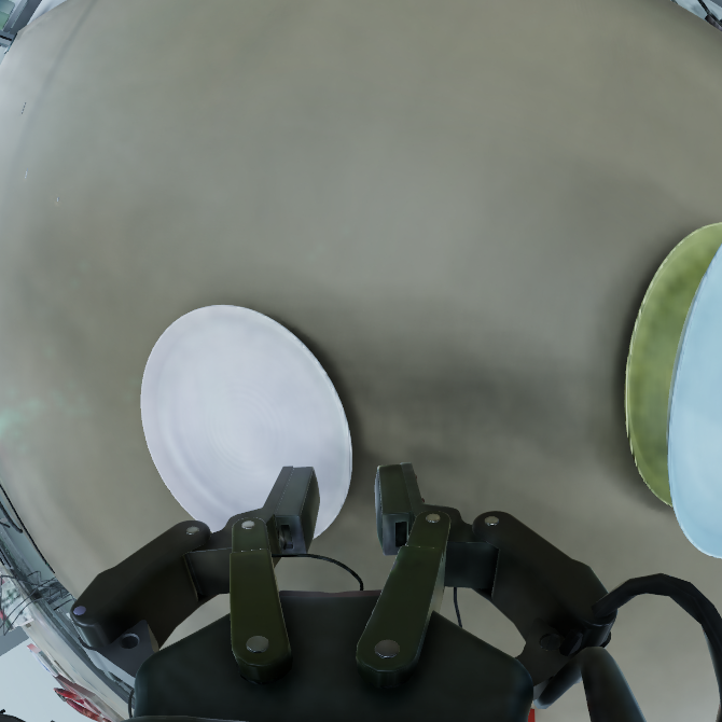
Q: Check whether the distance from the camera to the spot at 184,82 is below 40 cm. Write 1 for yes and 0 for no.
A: 1
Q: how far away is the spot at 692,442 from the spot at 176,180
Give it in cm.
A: 39.8
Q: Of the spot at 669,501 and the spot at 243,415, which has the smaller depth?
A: spot at 669,501
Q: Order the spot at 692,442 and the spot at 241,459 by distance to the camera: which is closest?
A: spot at 692,442
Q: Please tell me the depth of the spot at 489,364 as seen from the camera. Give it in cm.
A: 20.5
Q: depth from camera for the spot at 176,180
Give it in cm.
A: 25.1
